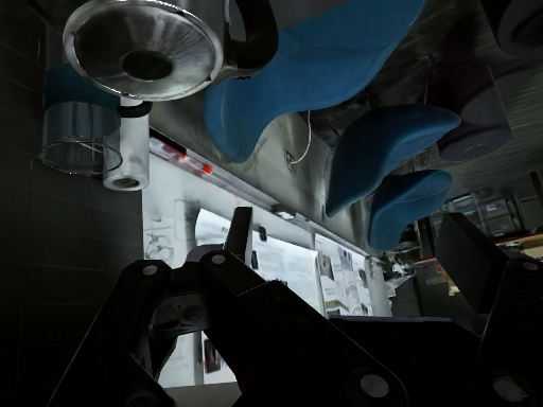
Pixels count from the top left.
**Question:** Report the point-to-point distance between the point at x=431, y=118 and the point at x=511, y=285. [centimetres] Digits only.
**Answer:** 190

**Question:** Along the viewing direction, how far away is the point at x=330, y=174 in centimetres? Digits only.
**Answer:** 209

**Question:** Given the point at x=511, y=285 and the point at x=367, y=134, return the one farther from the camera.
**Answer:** point at x=367, y=134

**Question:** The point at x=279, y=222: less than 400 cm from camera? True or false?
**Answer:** true

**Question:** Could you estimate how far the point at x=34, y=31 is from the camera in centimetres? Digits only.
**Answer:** 56

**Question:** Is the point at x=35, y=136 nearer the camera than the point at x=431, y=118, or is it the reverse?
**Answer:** point at x=35, y=136

